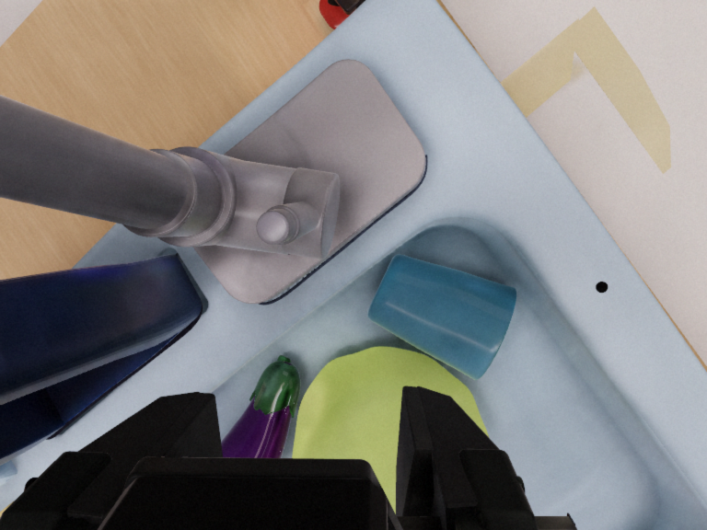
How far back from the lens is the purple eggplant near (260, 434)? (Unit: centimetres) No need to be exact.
The camera sees the purple eggplant near (260, 434) at a depth of 21 centimeters.
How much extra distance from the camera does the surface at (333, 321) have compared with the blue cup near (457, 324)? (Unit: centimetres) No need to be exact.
Measured from the camera, the surface at (333, 321) sits behind the blue cup near (457, 324) by 4 centimeters.
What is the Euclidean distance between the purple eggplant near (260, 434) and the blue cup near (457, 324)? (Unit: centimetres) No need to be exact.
distance from the purple eggplant near (260, 434) to the blue cup near (457, 324) is roughly 9 centimeters
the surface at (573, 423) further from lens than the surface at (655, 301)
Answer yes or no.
Yes.
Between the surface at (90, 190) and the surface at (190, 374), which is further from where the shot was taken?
When the surface at (190, 374) and the surface at (90, 190) are compared by camera distance, the farther is the surface at (190, 374).
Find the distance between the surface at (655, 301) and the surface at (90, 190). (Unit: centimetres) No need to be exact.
The surface at (655, 301) and the surface at (90, 190) are 16 centimeters apart.
